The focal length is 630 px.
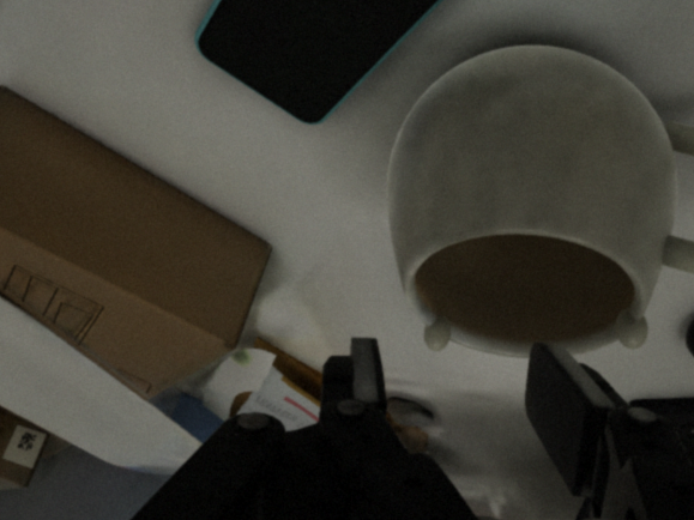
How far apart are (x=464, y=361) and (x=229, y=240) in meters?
0.209

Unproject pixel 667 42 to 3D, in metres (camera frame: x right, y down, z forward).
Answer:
(0.127, -0.087, 0.250)

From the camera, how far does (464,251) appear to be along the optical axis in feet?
1.024

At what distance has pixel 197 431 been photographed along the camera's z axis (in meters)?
0.660

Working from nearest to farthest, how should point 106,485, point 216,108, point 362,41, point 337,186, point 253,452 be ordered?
point 253,452
point 362,41
point 216,108
point 337,186
point 106,485

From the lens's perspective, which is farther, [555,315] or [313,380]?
[313,380]

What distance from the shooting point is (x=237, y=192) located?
384 millimetres

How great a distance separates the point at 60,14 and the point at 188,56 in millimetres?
64

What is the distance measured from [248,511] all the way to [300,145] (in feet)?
0.853

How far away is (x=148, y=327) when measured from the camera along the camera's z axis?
0.374 metres

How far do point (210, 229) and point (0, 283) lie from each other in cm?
12.3

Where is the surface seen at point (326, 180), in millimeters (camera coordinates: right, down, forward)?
(-12, -45, 358)

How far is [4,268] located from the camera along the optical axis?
35.4 centimetres

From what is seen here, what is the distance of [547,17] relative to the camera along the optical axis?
252 mm

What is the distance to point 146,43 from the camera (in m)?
0.308

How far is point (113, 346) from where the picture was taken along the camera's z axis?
1.339 ft

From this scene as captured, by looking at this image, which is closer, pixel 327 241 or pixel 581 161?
pixel 581 161
